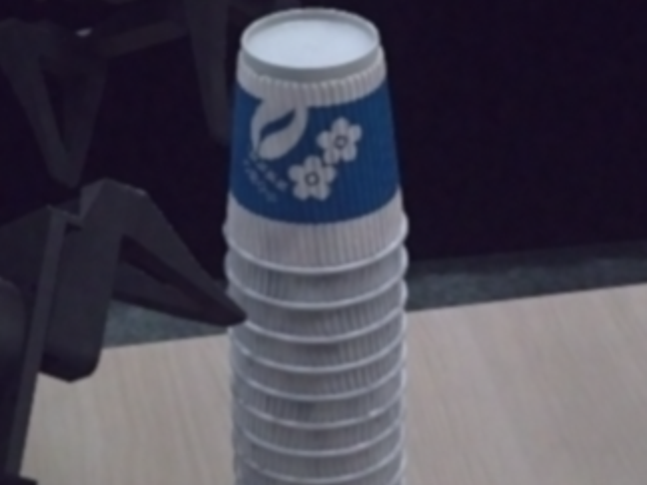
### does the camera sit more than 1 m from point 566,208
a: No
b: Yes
b

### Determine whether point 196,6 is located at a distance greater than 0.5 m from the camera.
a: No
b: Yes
b

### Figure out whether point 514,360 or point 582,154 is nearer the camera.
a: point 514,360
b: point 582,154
a

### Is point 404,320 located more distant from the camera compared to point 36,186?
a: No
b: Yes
a

